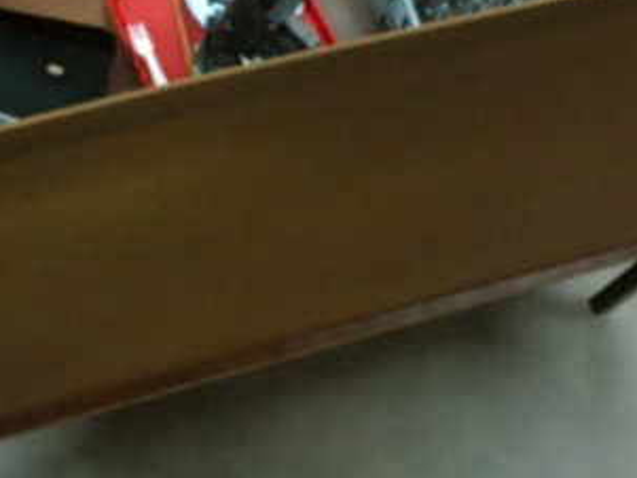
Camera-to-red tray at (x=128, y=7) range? Around 150.3 cm
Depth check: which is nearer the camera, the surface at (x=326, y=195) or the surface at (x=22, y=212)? The surface at (x=22, y=212)
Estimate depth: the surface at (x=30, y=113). Around 141.2 cm
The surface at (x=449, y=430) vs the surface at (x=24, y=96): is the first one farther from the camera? Yes
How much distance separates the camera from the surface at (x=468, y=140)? Around 80.2 cm
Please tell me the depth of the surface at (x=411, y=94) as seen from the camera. Around 67.6 cm
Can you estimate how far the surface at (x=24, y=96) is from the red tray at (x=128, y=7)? Around 21.9 cm
